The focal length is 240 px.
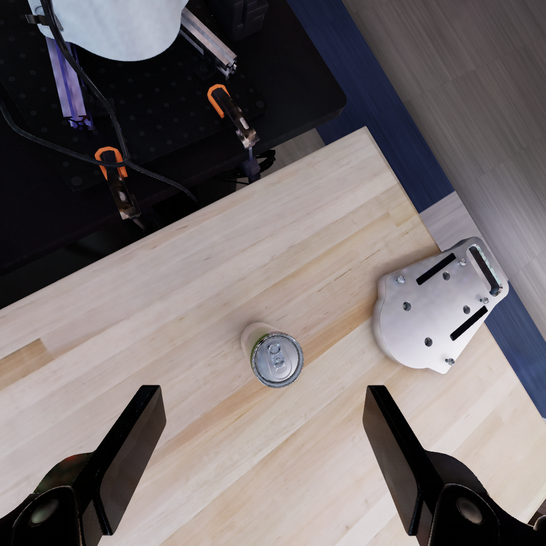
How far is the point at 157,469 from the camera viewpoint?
0.317 meters

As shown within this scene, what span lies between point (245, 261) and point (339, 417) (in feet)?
0.930

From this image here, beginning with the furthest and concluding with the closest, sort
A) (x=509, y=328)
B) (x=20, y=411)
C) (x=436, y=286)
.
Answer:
(x=509, y=328), (x=436, y=286), (x=20, y=411)

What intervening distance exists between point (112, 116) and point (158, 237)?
0.150 metres

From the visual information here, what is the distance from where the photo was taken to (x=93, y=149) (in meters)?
0.315

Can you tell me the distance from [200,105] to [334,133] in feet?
3.810

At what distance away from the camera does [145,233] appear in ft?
1.183

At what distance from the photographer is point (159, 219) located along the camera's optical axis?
1.474 ft

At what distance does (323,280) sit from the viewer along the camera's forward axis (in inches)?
15.66

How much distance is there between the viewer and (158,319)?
1.114 feet

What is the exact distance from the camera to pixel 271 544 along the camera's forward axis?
334mm

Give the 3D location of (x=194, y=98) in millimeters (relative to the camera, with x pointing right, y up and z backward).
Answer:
(-114, 256, -353)

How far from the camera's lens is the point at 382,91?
4.615 ft

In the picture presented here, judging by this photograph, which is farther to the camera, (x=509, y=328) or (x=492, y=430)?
(x=509, y=328)

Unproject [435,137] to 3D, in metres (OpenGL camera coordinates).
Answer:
(0.974, 0.814, -1.448)

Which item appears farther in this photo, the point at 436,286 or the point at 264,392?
the point at 436,286

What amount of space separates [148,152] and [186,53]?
0.171 metres
